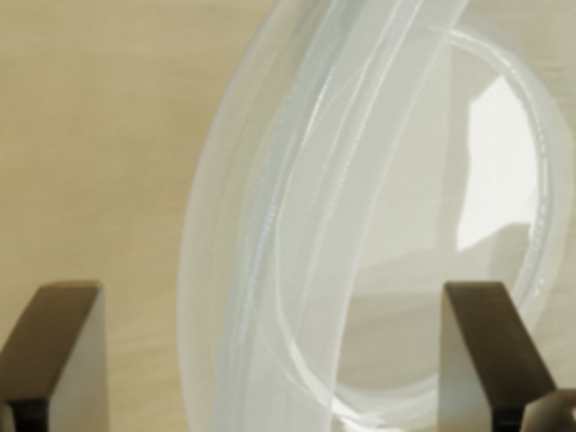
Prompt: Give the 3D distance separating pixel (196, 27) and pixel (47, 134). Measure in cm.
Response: Close to 3.0 cm.

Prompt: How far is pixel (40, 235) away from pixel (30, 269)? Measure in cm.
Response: It comes to 0.5 cm.

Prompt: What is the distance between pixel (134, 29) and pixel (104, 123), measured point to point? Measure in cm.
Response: Around 1.5 cm.

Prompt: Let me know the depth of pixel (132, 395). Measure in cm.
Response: I'd say 20.9 cm.

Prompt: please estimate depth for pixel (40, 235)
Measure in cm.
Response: Depth: 19.3 cm.

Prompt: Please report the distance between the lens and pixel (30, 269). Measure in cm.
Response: It's 19.3 cm away.

